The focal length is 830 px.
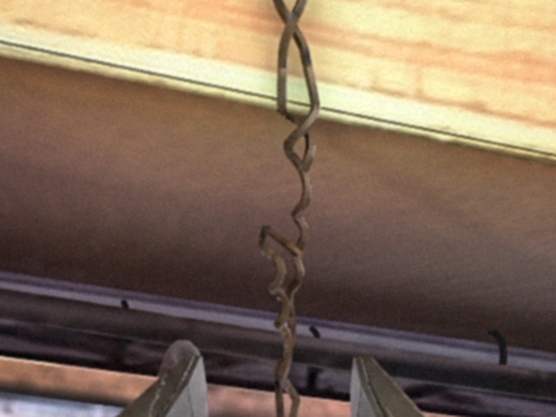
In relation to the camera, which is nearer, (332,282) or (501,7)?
(501,7)

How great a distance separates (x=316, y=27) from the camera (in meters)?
0.162

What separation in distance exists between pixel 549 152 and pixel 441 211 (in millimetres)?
54

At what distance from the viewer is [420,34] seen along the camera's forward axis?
167 millimetres

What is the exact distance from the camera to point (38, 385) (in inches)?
8.75

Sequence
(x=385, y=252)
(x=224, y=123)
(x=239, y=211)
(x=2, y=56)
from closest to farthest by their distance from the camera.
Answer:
1. (x=2, y=56)
2. (x=224, y=123)
3. (x=239, y=211)
4. (x=385, y=252)

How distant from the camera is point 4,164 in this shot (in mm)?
239

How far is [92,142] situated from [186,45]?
0.054m

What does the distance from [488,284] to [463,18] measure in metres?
0.185

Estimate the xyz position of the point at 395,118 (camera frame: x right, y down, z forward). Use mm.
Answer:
(23, -17, 162)

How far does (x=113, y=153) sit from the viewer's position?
208mm

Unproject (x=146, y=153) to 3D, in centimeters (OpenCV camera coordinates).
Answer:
(-3.2, -1.4, 20.4)

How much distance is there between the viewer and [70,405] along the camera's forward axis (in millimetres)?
224

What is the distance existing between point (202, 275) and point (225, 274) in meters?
0.027

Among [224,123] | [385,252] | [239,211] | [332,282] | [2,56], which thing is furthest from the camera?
[332,282]

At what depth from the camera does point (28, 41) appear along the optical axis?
150 mm

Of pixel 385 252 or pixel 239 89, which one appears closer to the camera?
pixel 239 89

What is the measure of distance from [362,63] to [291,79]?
1.5cm

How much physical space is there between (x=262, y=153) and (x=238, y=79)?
0.114ft

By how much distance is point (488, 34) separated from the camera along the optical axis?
0.170 m

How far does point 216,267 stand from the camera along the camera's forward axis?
16.03 inches

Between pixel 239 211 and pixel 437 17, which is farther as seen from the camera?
pixel 239 211

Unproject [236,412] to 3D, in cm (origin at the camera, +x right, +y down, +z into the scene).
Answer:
(-1.1, 5.7, 23.1)
